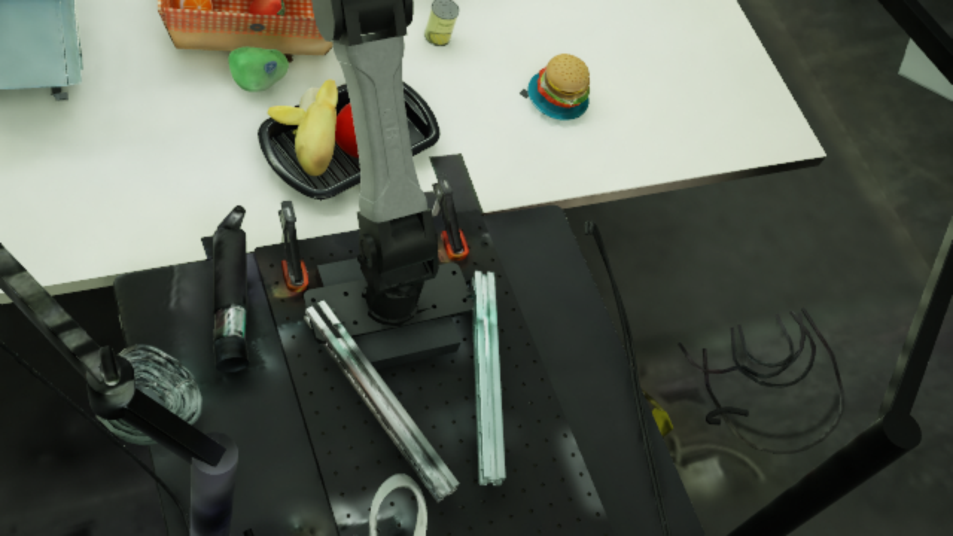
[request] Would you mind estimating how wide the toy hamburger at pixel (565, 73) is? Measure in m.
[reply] about 0.08m
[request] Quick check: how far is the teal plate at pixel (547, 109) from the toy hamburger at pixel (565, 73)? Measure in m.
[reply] about 0.06m
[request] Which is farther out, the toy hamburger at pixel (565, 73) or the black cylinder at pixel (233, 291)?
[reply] the toy hamburger
